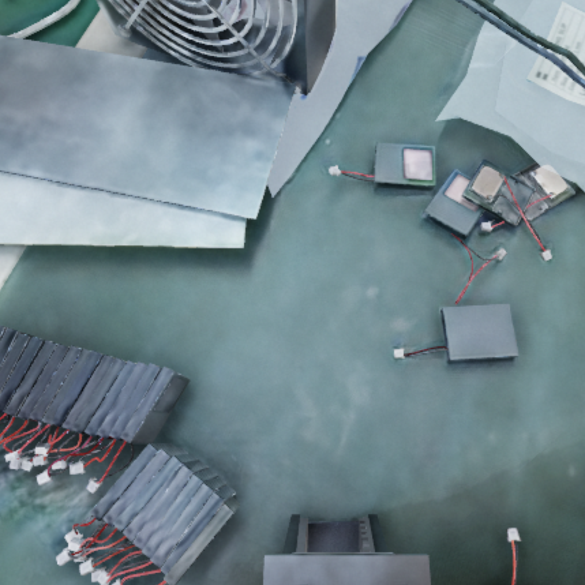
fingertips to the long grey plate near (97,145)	208 millimeters
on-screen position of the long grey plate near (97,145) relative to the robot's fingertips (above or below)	above
